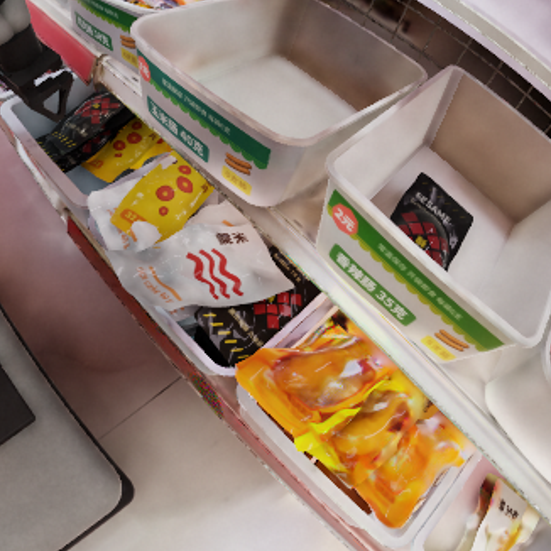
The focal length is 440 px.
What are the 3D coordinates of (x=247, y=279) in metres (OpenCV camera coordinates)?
(-0.031, 0.005, 0.480)

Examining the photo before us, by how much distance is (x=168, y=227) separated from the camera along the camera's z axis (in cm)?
49.0

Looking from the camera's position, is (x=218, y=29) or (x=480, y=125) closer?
(x=218, y=29)

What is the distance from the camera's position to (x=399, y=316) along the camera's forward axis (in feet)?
1.142

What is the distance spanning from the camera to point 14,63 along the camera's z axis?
0.402 meters

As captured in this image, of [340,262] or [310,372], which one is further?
[310,372]

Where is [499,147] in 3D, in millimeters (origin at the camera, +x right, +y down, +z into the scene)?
(272, -147, 462)

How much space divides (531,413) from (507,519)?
378 millimetres

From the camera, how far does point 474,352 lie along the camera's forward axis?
0.313m

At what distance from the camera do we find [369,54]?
46.8 centimetres

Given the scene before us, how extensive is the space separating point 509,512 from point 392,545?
0.933ft

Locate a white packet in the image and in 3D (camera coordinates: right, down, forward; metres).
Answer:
(229, 257), at (-0.052, -0.020, 0.487)

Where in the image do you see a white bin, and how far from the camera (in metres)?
(279, 68), 0.513 metres

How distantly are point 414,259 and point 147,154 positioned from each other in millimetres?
536

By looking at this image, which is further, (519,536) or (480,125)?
(519,536)

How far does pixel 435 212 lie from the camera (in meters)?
0.440

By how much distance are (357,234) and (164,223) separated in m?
0.256

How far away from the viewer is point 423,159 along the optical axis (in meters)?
0.498

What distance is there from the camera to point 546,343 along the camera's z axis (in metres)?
0.280
